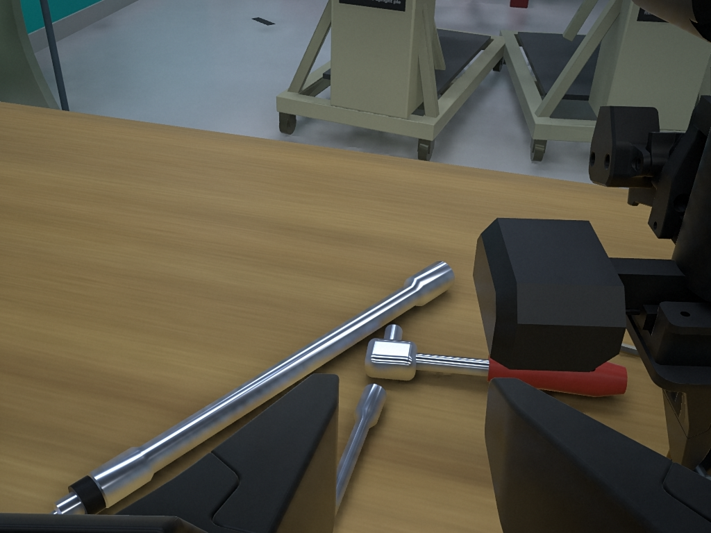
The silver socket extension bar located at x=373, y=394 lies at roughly 38.9 centimeters from the camera.
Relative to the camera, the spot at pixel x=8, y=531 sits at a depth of 3.3 centimeters.
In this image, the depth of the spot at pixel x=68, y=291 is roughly 48.4 centimeters.
